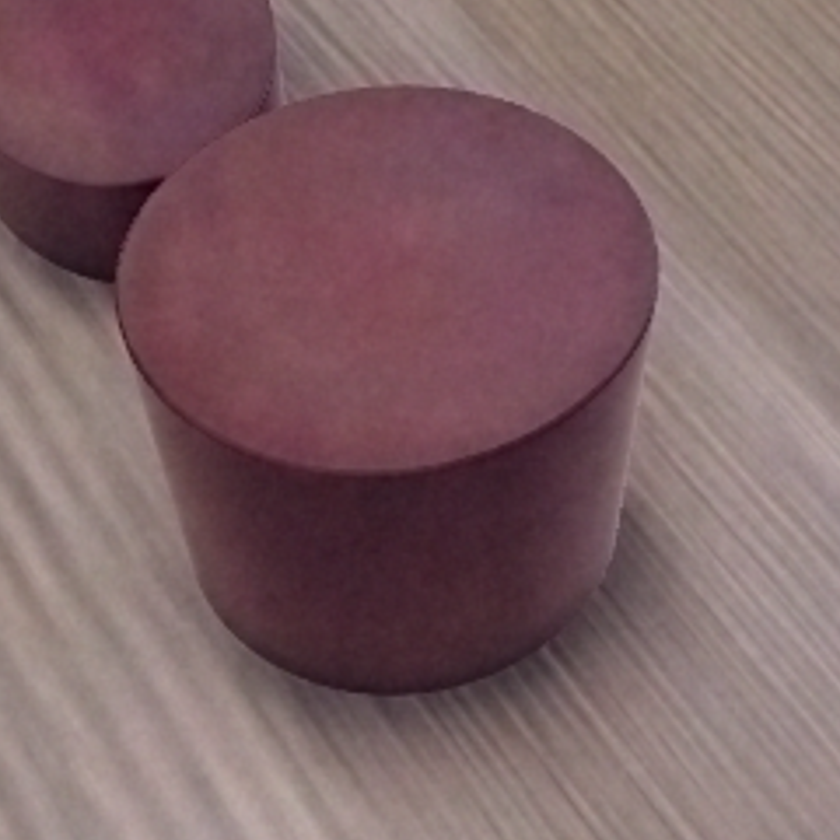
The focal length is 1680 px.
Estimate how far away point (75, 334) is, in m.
0.171
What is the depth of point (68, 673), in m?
0.153
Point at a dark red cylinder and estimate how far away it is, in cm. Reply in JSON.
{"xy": [428, 432], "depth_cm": 12.0}
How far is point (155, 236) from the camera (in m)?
0.128
